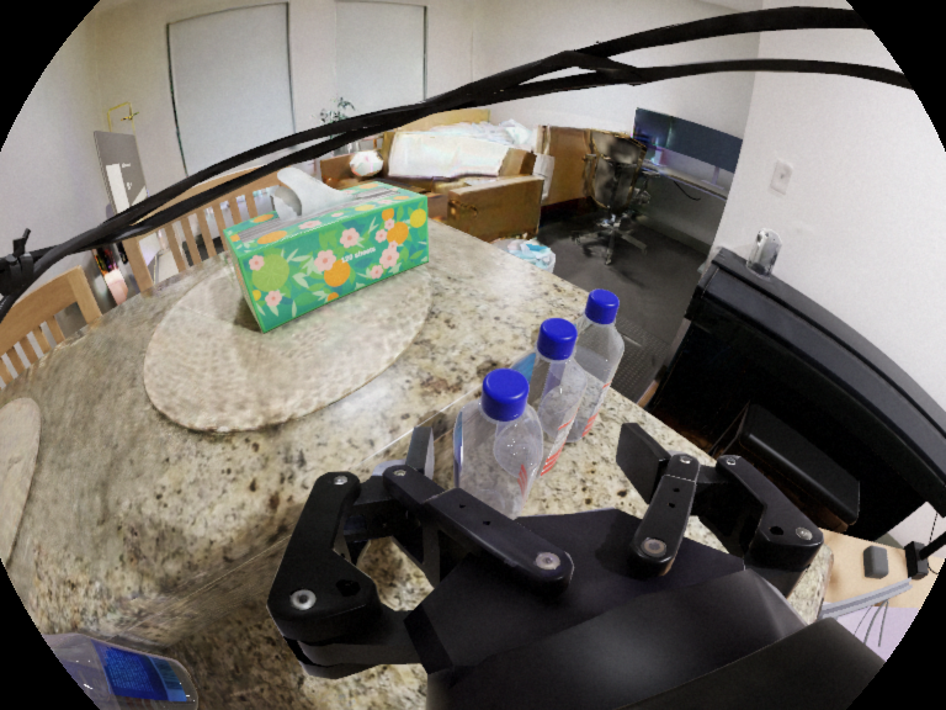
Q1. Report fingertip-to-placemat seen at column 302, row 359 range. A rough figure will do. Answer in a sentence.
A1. The Euclidean distance from the gripper fingertips to the placemat seen at column 302, row 359 is 0.23 meters.

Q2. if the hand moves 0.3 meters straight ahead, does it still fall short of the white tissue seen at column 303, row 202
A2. no

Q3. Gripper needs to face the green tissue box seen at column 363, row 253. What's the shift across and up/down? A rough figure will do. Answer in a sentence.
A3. To face the green tissue box seen at column 363, row 253 head-on, the hand should translate 0.14 meters left and 0.11 meters up.

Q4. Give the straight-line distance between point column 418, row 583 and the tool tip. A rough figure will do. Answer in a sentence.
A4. The distance from the fingertips to point column 418, row 583 is 0.21 meters.

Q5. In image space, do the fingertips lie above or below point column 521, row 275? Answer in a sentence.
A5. In the camera image, the fingertips are below point column 521, row 275.

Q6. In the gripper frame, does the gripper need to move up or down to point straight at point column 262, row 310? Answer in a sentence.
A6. In the gripper's own frame, pointing straight at point column 262, row 310 requires the gripper to move up.

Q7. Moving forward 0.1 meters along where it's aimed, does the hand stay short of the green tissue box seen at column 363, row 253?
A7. yes

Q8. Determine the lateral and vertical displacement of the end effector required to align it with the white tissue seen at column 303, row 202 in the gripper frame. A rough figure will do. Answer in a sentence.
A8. Aligning the claw with the white tissue seen at column 303, row 202 in the gripper frame takes 0.20 meters left and 0.17 meters up.

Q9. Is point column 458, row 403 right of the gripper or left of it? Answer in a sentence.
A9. From the hand's current position, point column 458, row 403 is to the left.

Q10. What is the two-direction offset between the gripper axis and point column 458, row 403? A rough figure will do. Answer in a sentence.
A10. The alignment correction needed for point column 458, row 403 in the gripper's frame is 0.03 meters left and 0.03 meters down.

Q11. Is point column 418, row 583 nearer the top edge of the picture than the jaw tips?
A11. No.

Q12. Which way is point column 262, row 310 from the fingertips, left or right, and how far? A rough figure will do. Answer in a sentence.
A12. In the left-right direction, point column 262, row 310 is displaced from the claw by 0.23 meters left.

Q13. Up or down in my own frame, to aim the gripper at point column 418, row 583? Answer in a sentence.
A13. For pointing at point column 418, row 583, the required vertical shift in the gripper's own frame is down.

